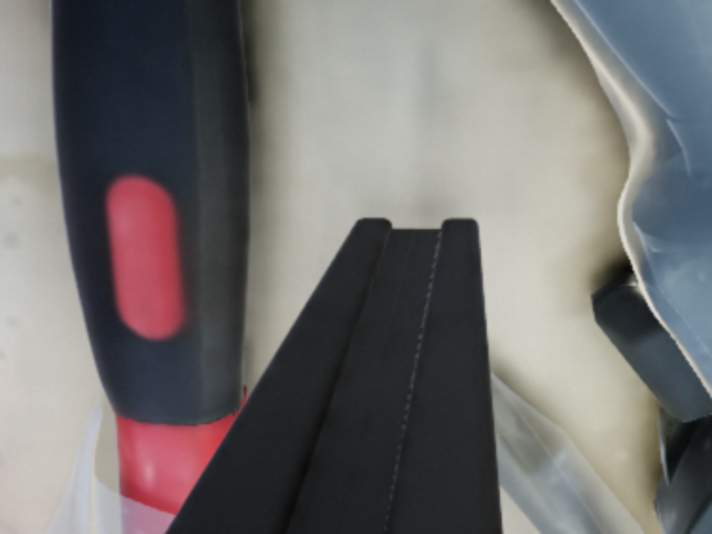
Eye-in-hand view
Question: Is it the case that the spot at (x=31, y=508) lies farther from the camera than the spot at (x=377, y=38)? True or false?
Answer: True.

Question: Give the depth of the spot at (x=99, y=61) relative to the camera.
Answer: 8.1 cm.

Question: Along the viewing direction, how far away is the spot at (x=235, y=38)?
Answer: 8.2 cm.

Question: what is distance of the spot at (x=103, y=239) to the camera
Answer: 9.1 cm.

